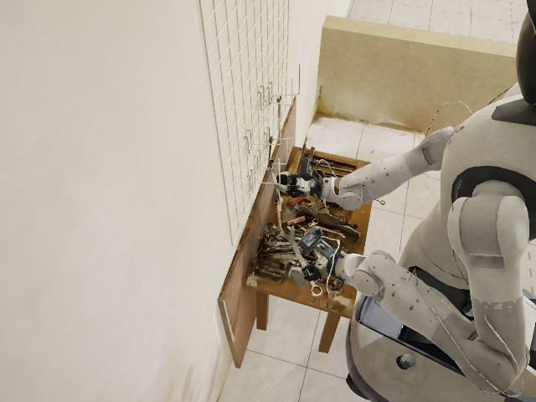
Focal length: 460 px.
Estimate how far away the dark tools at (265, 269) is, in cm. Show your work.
Real size ≈ 10.2 cm
Opposite edges: (254, 268), (284, 273)
Apparent size = √((284 − 254)² + (273 − 268)²) = 30 px
Depth = focal length × real size / apparent size = 460 × 10.2 / 30 = 156.4 cm
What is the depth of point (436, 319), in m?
0.987
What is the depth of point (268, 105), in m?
1.432
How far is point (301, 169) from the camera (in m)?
1.416
